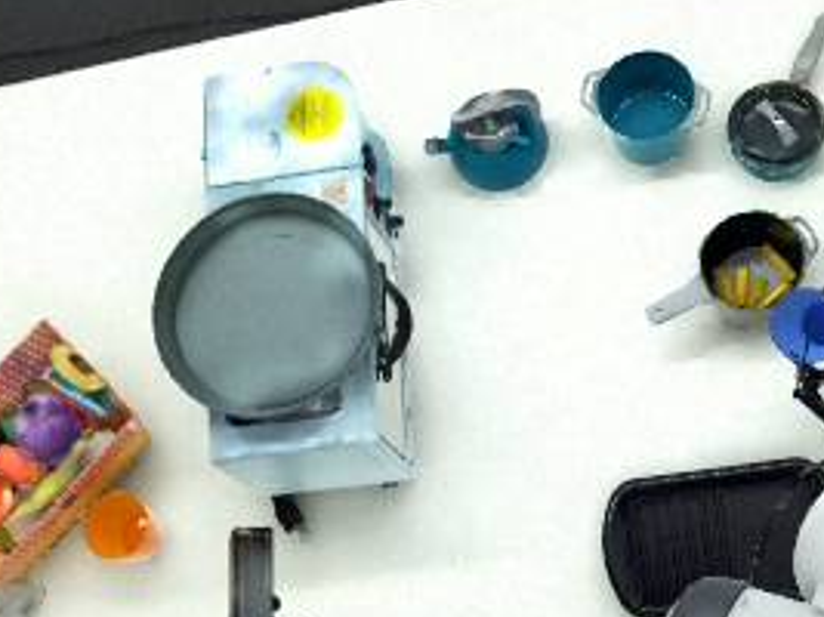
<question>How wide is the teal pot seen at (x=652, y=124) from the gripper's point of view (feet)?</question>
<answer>Approximately 0.4 ft.</answer>
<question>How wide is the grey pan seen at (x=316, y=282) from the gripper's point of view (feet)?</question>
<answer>Approximately 0.8 ft.</answer>
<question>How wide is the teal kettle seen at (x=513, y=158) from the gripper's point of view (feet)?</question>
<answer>Approximately 0.5 ft.</answer>
